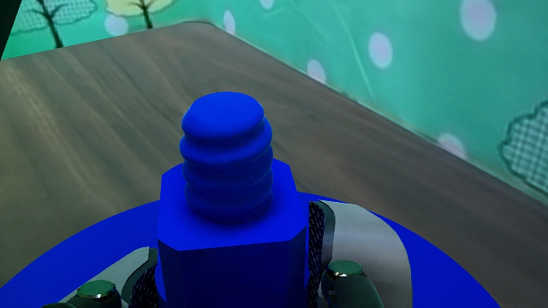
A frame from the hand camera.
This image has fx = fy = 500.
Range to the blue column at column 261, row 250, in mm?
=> approx. 116 mm
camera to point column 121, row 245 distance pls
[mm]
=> approx. 215 mm
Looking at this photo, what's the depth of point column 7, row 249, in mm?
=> approx. 281 mm
